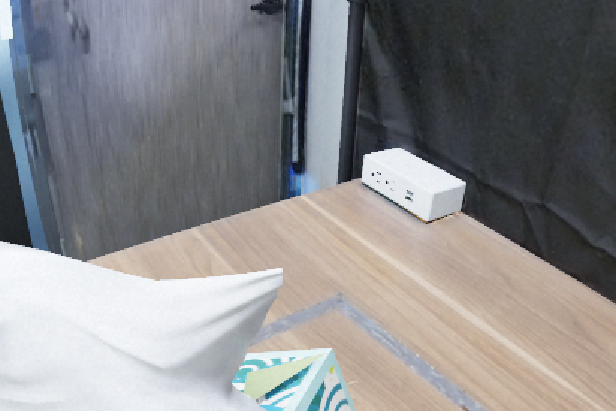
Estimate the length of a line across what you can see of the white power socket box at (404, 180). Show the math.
Actual span ≈ 15.9 cm
Edges: (363, 158), (458, 210)
Apparent span = √((458 - 363)² + (210 - 158)²) = 108 px
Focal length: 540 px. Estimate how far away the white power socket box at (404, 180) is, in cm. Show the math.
Distance from the camera = focal length × actual span / apparent span = 540 × 15.9 / 108 = 79.5 cm
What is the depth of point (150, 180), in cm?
190.8
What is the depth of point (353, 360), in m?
0.49
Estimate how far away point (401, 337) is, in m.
0.52
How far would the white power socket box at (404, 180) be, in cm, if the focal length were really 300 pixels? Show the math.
Distance from the camera = focal length × actual span / apparent span = 300 × 15.9 / 108 = 44.2 cm
